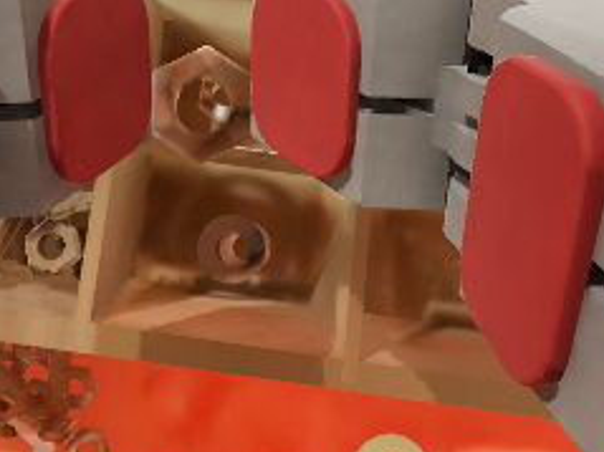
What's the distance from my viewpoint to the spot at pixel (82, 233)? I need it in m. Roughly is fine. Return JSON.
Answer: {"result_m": 0.18}
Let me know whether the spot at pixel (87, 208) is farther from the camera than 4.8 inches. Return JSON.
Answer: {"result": true}
